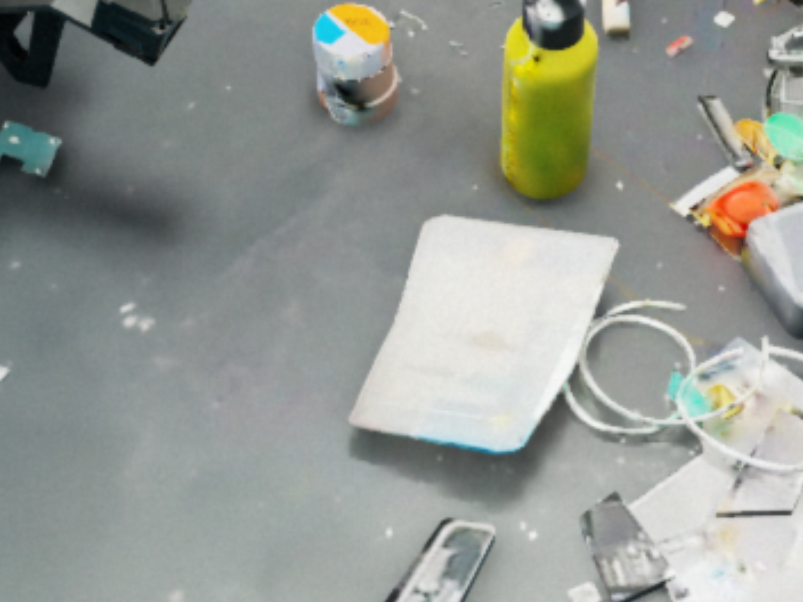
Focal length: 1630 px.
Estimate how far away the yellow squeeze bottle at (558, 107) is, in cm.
63.4
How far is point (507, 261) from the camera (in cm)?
60.1
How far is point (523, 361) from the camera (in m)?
0.573
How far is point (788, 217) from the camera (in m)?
0.630
